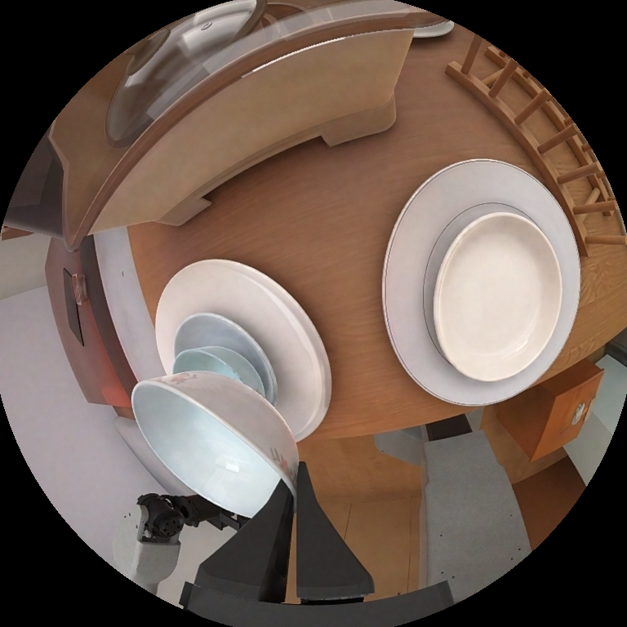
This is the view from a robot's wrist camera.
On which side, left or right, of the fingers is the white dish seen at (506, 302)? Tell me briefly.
The answer is right.
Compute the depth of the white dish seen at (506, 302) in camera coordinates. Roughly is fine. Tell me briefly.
Maybe 6 inches.
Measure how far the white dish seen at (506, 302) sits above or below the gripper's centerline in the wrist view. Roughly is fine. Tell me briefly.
3 inches up.
